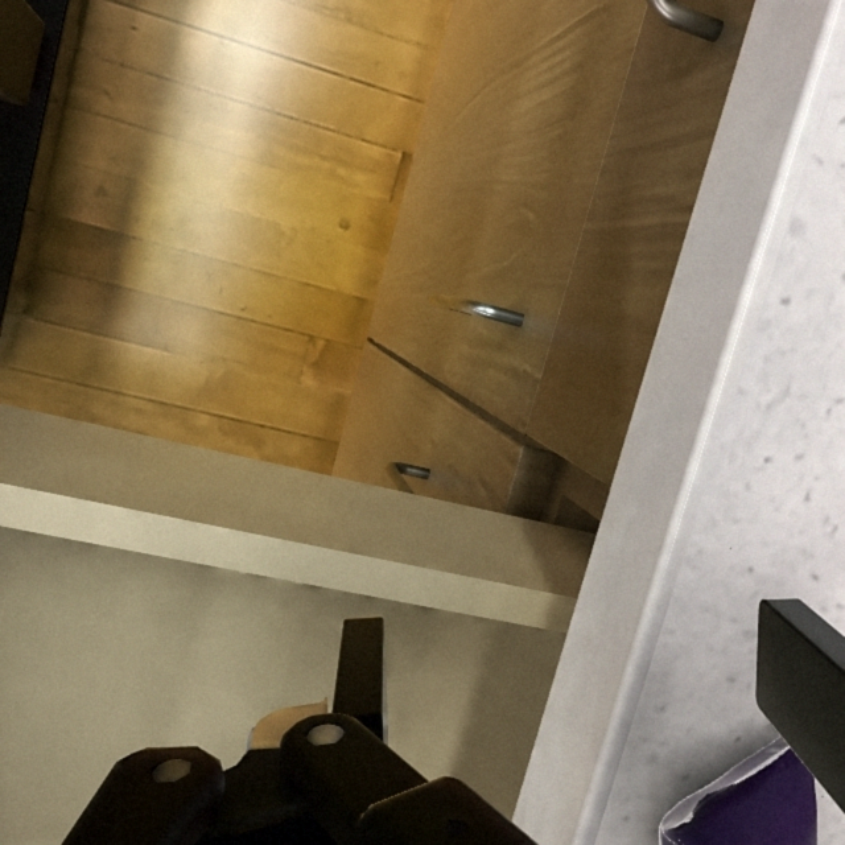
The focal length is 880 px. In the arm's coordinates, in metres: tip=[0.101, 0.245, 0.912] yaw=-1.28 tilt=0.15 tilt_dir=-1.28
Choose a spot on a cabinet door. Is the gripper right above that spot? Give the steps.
Cabinet door: at (563, 60)
Spot straight below the gripper: (299, 323)
Offset right in the picture ≈ 0.123 m
Offset up in the picture ≈ 0.175 m
Picture right, in the arm's axes = (cos(yaw), sin(yaw)) = (cos(-1.28), sin(-1.28)) = (0.287, -0.958)
Picture up, in the arm's axes = (-sin(yaw), cos(yaw)) = (0.958, 0.287)
Move = offset right * picture right + offset up * picture up = 0.123 * (0.287, -0.958) + 0.175 * (0.958, 0.287) = (0.203, -0.068) m
New position = tip + move = (0.101, 0.245) + (0.203, -0.068) = (0.304, 0.177) m
Distance to move = sqrt(0.203^2 + (-0.068)^2) = 0.214 m
Lined up (within 0.02 m)? 0.214 >= 0.02, so no
